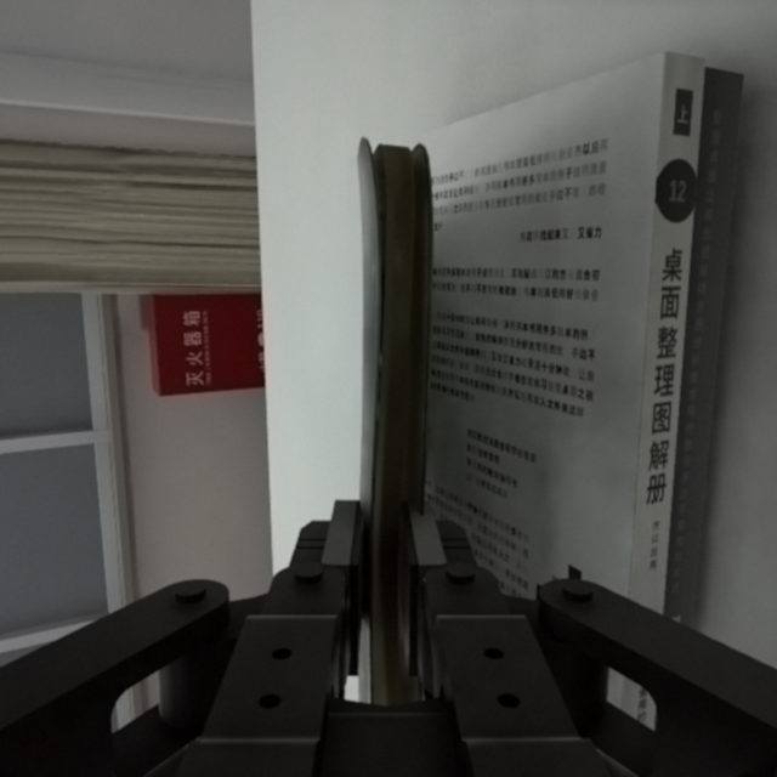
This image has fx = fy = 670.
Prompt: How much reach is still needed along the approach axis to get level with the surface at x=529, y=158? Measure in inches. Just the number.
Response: 2.7

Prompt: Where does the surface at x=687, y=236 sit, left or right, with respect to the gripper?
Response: right

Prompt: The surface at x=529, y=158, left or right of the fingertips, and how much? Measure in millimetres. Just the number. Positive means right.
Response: 45

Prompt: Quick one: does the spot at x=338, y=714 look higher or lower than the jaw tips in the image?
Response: Lower

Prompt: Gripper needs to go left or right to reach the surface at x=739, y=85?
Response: right

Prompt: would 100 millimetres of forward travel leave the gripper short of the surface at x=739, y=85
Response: Nope

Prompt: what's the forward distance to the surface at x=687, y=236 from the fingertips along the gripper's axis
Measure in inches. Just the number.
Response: 1.2

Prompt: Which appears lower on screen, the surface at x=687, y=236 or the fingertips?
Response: The fingertips

